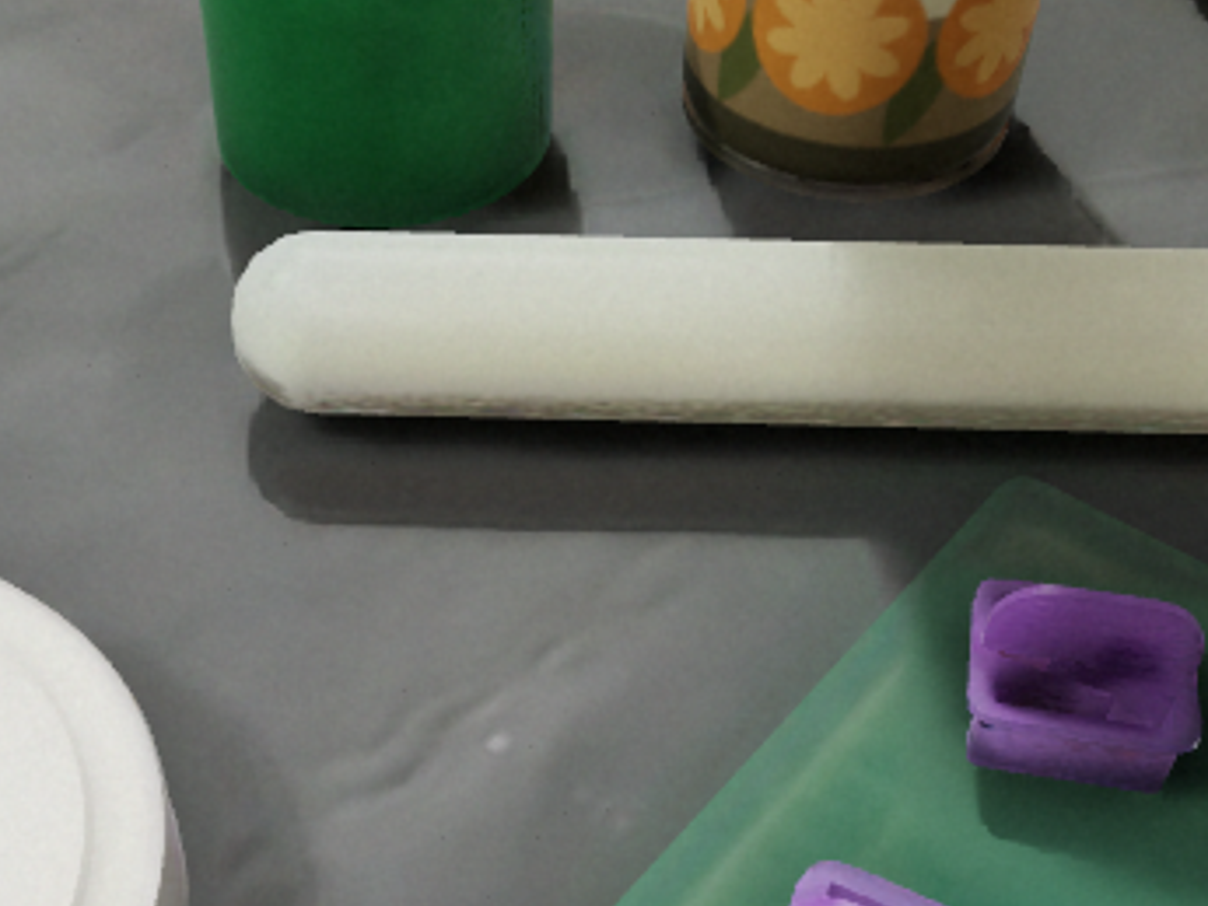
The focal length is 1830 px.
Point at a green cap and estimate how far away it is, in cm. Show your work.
Location: (362, 5)
Edge pixels: (203, 19), (553, 19)
Size in the image = 553 - 203 = 350 px
Physical size ≈ 5.6 cm
Depth = focal length * physical size / size in the image = 1830 * 5.6 / 350 = 29.3 cm
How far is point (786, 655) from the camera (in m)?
0.243
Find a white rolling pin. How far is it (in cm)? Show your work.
Location: (470, 299)
Edge pixels: (921, 426), (925, 245)
Size in the image = sqrt((925 - 921)^2 + (426 - 245)^2) = 181 px
Physical size ≈ 2.5 cm
Depth = focal length * physical size / size in the image = 1830 * 2.5 / 181 = 25.3 cm
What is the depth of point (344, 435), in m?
0.271
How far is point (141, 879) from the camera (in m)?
0.200
